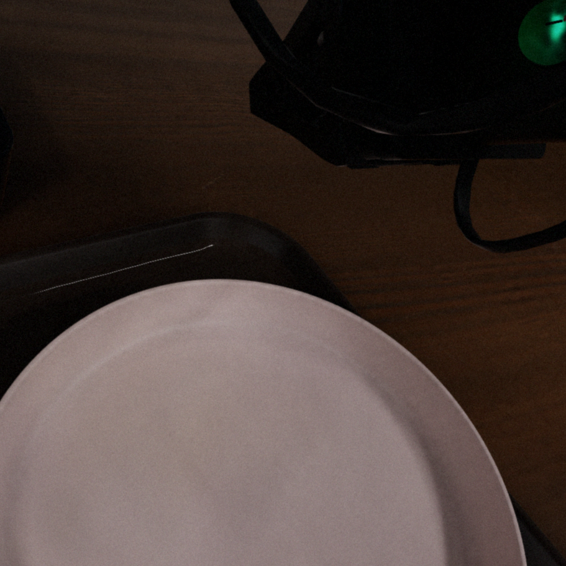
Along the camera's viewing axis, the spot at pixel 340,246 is 14 inches out.
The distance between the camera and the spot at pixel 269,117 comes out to 10 inches.
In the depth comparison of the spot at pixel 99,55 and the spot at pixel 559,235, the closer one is the spot at pixel 559,235.
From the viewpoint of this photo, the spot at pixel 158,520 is 8 inches away.
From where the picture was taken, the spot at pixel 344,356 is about 10 inches away.
